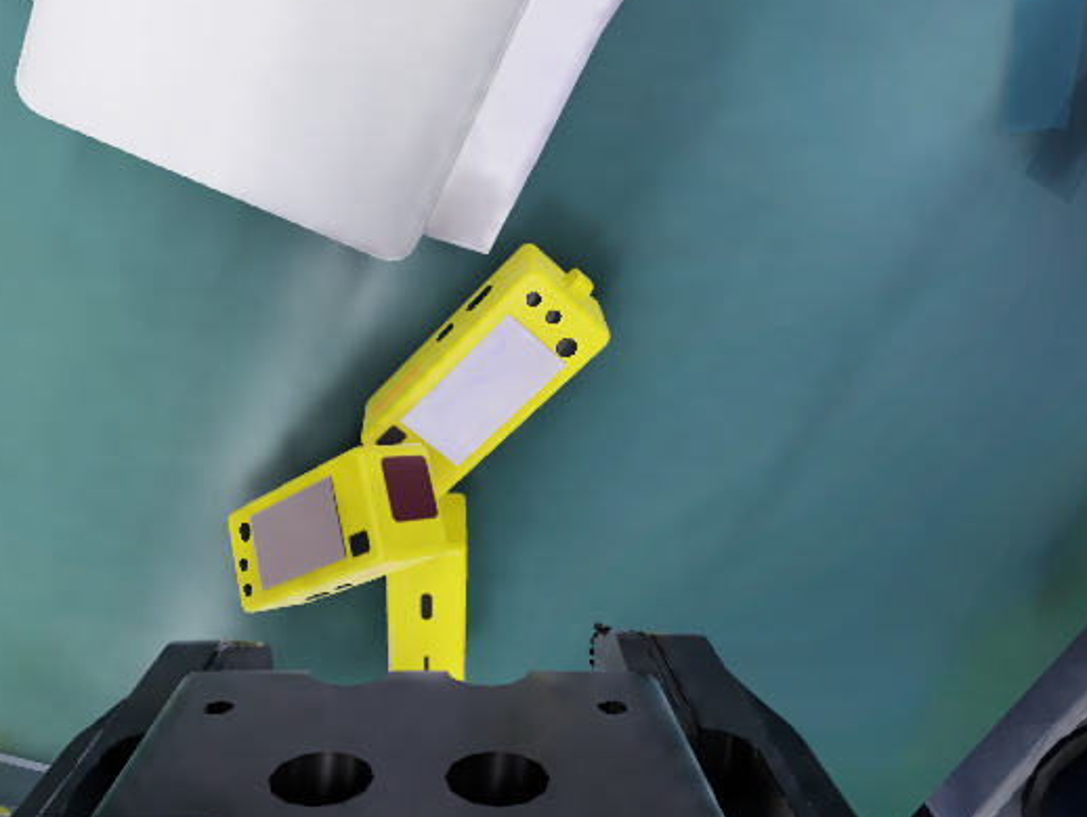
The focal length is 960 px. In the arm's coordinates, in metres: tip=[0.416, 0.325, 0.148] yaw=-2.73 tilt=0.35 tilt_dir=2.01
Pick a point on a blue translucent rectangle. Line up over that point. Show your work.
Blue translucent rectangle: pixel (1041, 95)
Going straight down, the gripper lands at: (441, 400)
Gap right in the picture ≈ 0.134 m
Gap up in the picture ≈ 0.067 m
Picture right, in the arm's axes = (cos(yaw), sin(yaw)) = (cos(-2.73), sin(-2.73)) = (-0.916, -0.400)
Picture up, in the arm's axes = (-sin(yaw), cos(yaw)) = (0.400, -0.916)
Move = gap right × picture right + gap up × picture up = 0.134 × (-0.916, -0.400) + 0.067 × (0.400, -0.916) = (-0.096, -0.115) m
New position = tip + move = (0.416, 0.325) + (-0.096, -0.115) = (0.320, 0.210) m
Length of the move = √((-0.096)² + (-0.115)²) = 0.150 m
Already lined up (within 0.02 m)? 0.150 ≥ 0.02, so no
